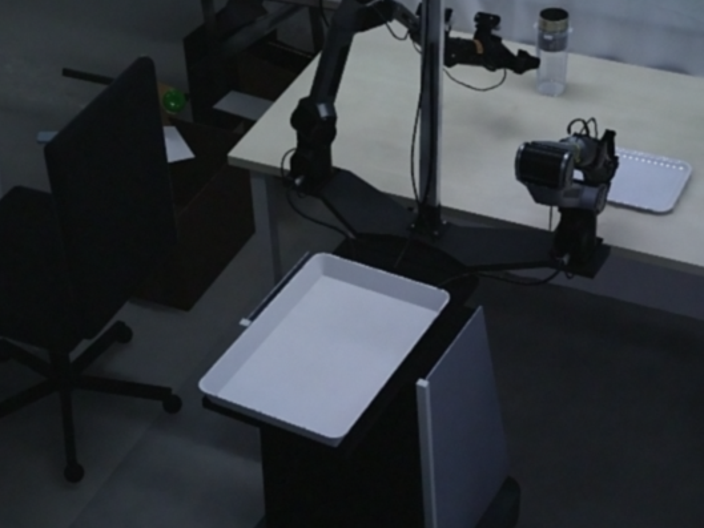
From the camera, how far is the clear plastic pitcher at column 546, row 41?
3.69 m

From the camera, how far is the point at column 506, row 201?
3.45 m

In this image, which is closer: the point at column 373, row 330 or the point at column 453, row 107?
The point at column 373, row 330

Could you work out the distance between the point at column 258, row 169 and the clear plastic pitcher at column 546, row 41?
0.71 m

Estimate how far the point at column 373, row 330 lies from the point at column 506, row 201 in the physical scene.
0.52 m

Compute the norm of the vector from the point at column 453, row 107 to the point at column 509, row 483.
0.87 m

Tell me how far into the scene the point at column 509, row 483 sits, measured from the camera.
3.67 m

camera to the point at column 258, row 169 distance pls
3.62 m

